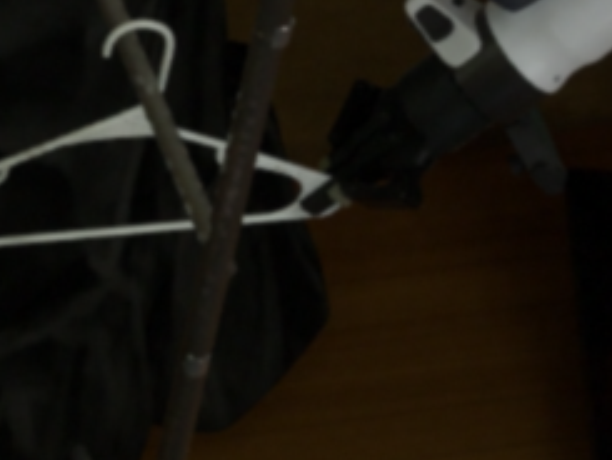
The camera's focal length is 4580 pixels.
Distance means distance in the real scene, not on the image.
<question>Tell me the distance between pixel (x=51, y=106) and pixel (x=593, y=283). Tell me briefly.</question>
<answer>My estimate is 2.4ft.</answer>
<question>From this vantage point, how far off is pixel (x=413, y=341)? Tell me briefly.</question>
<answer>It's about 14.9ft away.</answer>
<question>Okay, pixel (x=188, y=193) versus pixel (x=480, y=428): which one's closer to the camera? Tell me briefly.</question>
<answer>Pixel (x=188, y=193) is closest.</answer>
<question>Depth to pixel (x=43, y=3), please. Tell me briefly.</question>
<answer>13.0ft from the camera.</answer>
